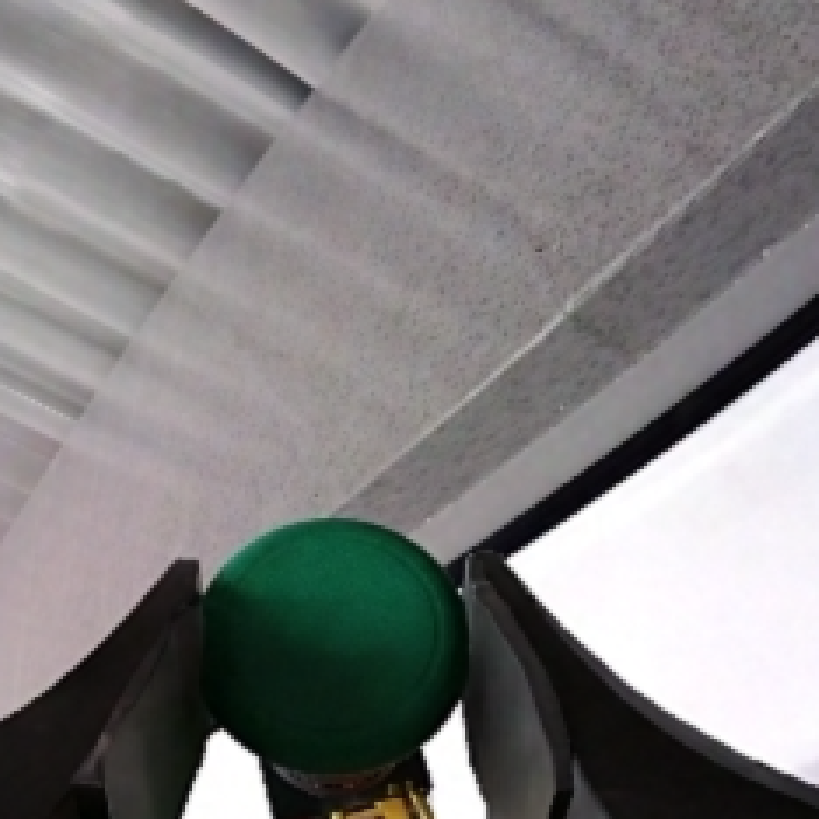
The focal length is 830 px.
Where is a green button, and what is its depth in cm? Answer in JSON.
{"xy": [285, 631], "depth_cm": 10.5}
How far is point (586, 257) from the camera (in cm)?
29.2
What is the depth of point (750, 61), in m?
0.250
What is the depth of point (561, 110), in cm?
35.7
